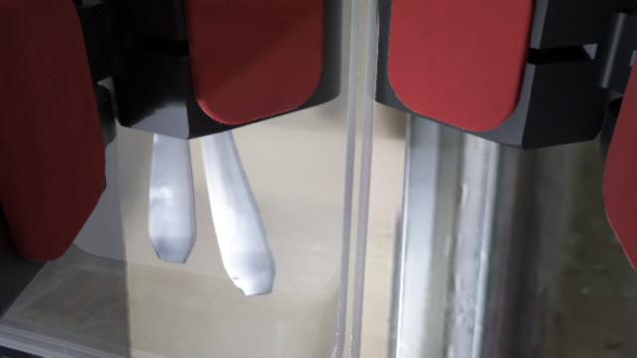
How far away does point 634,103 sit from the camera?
82 mm

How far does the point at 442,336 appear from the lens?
239mm

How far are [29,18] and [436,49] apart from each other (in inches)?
2.92

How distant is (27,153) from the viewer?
7.0 centimetres

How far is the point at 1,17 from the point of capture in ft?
0.21

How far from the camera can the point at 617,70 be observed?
108 millimetres

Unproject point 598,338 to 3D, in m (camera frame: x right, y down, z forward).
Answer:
(0.178, 0.101, 0.369)

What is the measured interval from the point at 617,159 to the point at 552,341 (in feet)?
1.08

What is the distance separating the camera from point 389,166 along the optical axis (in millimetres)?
235

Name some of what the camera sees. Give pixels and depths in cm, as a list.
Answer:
- steel spoon (253, 246): 19.1 cm
- steel spoons (167, 215): 20.1 cm

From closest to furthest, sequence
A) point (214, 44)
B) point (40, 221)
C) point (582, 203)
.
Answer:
point (40, 221) → point (214, 44) → point (582, 203)

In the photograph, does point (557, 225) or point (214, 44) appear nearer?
point (214, 44)

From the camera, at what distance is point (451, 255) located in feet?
0.76

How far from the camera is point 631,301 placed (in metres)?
0.36

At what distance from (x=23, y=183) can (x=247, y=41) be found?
5.5 centimetres

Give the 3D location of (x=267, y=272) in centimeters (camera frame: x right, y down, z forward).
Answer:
(-1.7, 3.1, 19.3)

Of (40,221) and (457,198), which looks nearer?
(40,221)

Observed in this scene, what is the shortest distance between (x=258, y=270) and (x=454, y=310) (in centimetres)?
8.9
